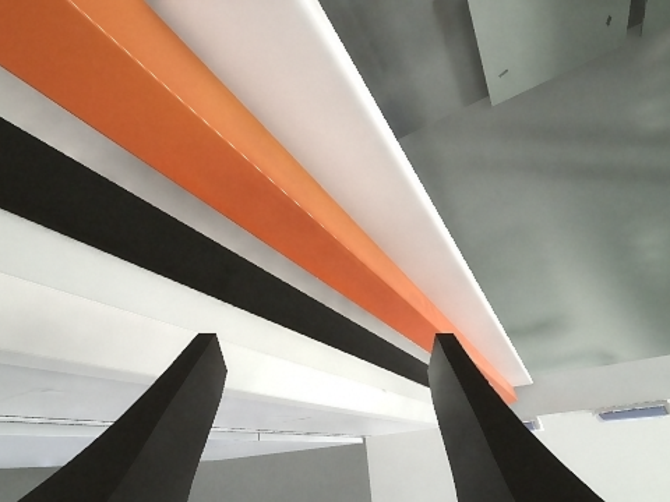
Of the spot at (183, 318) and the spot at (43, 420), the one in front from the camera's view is the spot at (183, 318).
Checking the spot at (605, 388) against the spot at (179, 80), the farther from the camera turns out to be the spot at (605, 388).
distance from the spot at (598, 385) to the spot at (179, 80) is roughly 73.9cm
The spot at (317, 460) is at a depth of 162.1cm.
